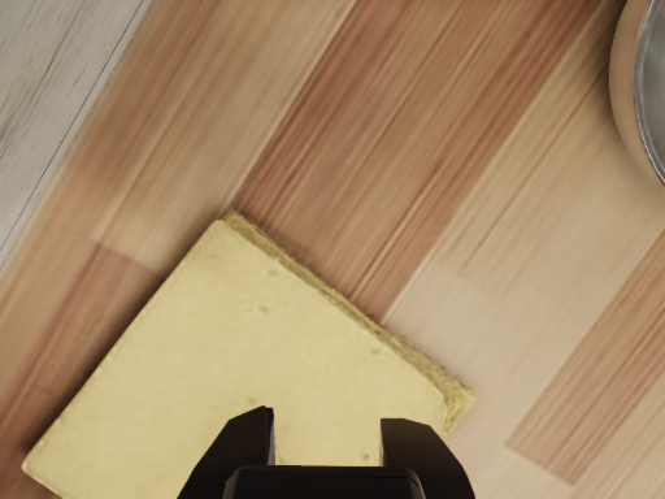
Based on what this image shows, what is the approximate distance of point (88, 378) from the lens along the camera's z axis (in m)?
0.244

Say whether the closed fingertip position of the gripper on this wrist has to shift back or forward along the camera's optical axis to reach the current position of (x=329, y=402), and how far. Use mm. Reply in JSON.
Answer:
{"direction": "forward", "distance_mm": 67}

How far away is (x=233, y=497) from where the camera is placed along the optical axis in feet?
0.343

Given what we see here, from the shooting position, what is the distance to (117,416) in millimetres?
247

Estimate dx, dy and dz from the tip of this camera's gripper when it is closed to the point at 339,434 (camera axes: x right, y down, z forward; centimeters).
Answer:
(0.3, 1.1, 7.1)

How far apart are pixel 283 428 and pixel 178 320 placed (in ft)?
0.163

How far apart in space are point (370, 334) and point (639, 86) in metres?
0.107

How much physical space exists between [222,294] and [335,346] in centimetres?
3.9

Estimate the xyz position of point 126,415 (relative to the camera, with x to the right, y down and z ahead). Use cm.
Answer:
(-6.6, 5.3, 24.7)

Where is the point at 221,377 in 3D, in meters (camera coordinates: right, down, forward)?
(-0.035, 0.041, 0.245)

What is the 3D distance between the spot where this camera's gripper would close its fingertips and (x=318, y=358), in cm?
6.5

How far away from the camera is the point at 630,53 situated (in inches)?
8.38

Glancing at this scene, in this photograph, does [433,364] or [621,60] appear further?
[433,364]

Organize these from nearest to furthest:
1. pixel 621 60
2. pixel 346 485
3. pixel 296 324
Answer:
1. pixel 346 485
2. pixel 621 60
3. pixel 296 324

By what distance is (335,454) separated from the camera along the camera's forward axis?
0.255 m

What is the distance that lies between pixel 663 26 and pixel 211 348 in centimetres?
16.9

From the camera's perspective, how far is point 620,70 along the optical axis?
22.1 centimetres

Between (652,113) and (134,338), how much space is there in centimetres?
17.5

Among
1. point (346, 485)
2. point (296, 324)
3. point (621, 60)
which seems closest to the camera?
point (346, 485)

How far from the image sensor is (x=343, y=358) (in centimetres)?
24.6

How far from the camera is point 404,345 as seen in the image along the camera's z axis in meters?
0.251

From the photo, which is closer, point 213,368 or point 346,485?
point 346,485

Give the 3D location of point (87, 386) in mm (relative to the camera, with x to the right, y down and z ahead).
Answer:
(-77, 43, 244)

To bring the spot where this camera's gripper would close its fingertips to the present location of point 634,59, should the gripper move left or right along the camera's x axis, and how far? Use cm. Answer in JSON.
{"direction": "right", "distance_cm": 8.1}

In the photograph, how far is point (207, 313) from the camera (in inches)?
9.43

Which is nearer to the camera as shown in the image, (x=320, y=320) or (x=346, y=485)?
(x=346, y=485)

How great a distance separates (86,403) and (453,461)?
0.137m
